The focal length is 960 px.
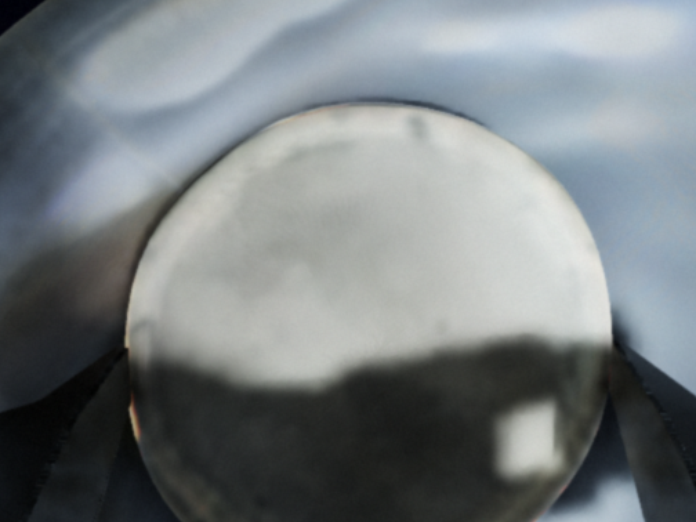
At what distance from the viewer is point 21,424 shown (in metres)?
0.143

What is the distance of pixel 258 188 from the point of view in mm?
169

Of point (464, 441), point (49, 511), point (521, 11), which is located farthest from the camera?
point (464, 441)

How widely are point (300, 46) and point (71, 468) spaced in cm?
7.3

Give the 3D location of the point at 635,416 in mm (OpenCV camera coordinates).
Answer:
(47, 25, 156)

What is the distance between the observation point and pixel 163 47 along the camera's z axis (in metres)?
0.140

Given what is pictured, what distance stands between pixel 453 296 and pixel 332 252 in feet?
0.074

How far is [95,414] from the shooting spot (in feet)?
0.502

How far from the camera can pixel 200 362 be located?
0.173 metres

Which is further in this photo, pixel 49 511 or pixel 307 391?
pixel 307 391

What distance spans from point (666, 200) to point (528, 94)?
0.110 ft

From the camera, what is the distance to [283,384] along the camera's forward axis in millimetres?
172

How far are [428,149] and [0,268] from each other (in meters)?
0.073

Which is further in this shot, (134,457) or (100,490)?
(134,457)

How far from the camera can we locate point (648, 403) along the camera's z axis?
0.148 meters

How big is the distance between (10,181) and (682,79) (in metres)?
0.106

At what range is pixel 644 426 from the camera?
0.151 m

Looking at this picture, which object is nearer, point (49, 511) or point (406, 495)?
point (49, 511)

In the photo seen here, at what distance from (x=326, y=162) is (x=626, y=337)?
7.0cm

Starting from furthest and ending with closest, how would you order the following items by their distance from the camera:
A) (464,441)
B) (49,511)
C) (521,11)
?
(464,441) → (521,11) → (49,511)

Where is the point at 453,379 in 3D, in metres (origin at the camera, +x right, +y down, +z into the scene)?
(0.019, 0.021, 0.171)

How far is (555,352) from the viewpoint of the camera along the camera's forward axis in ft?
0.562

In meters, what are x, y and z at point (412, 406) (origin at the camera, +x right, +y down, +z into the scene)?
(0.011, 0.026, 0.172)
